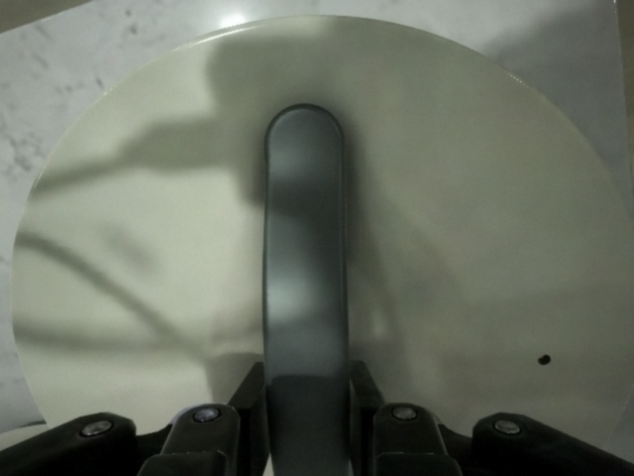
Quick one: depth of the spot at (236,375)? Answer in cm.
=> 13.4 cm
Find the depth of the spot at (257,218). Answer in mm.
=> 118 mm
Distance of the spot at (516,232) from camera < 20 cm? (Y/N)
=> Y
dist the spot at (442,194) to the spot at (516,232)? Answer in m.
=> 0.024 m
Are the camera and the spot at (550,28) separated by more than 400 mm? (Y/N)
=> N
